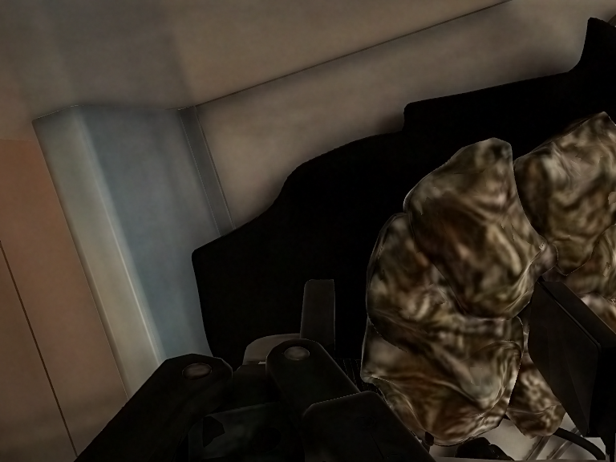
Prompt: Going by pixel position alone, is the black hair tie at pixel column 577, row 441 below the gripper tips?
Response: yes

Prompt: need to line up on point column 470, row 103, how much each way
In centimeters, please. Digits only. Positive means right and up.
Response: (2.0, 4.7)

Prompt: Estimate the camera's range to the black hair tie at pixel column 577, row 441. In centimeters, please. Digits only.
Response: 23.5

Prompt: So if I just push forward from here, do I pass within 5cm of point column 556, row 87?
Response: no

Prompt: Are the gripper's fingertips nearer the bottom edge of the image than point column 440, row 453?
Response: no

